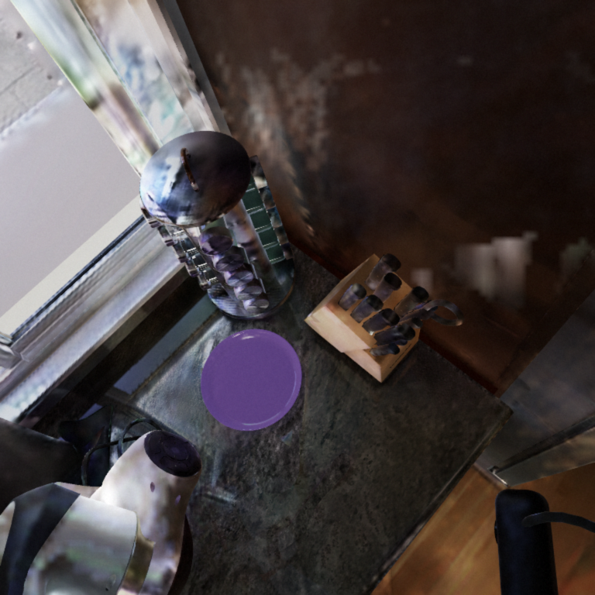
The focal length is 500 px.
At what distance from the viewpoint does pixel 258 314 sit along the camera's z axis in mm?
956

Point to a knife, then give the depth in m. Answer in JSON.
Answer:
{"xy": [395, 336], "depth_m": 0.633}

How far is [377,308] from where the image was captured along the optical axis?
1.998ft

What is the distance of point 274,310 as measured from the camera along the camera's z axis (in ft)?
3.164

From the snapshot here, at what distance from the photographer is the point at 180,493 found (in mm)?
517

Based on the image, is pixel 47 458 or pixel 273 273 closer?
pixel 47 458

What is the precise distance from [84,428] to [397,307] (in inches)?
24.09

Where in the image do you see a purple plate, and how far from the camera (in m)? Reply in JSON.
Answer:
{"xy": [257, 369], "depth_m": 0.926}

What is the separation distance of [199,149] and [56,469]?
0.559 m

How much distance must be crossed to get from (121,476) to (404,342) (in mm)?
382

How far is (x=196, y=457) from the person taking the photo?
0.554m

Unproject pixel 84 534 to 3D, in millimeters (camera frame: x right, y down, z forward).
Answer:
(-190, 211, 449)

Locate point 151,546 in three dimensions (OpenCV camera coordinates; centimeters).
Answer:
(-13.8, 23.6, 47.7)

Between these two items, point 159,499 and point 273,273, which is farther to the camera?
point 273,273

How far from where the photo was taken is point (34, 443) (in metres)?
0.761

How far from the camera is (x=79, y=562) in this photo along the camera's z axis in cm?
43.8

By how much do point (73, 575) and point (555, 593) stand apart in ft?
1.243

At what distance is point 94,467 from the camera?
902mm

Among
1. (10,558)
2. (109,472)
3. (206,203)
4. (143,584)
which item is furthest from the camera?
(206,203)
